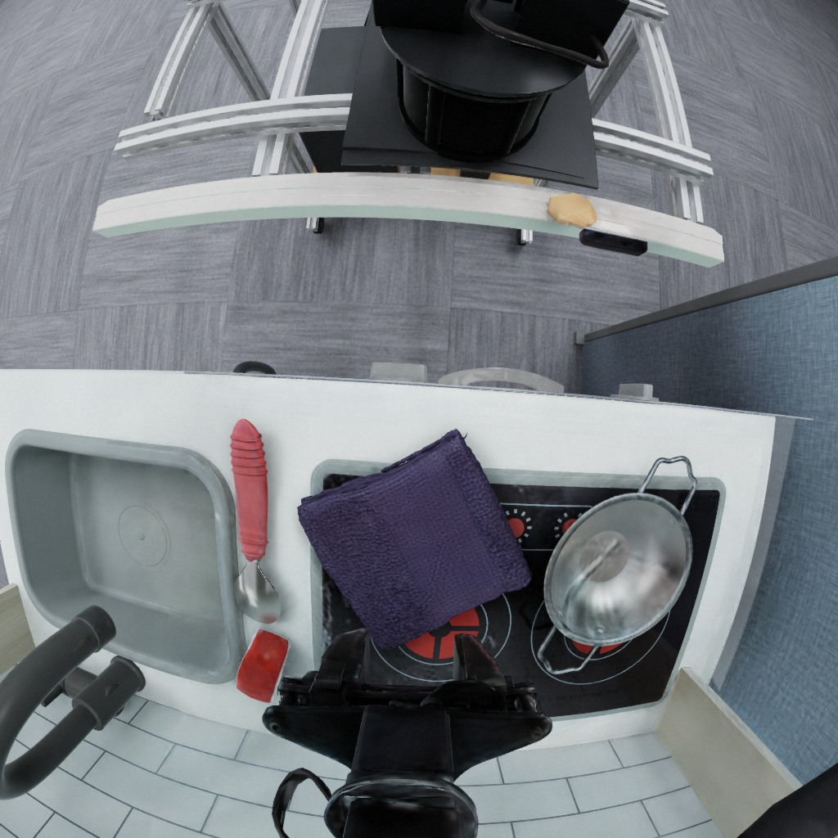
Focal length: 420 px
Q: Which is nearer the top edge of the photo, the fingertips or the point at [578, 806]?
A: The fingertips.
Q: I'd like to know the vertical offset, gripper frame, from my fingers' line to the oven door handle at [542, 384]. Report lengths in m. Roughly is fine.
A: 0.15 m up.
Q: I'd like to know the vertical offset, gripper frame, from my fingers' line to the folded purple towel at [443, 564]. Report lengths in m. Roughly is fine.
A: 0.03 m up.
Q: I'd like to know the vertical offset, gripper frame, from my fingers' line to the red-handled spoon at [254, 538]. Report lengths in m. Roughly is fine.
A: 0.04 m up.
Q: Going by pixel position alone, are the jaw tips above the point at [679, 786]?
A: Yes.
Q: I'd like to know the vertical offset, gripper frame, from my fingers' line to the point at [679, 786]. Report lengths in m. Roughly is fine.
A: 0.17 m down.
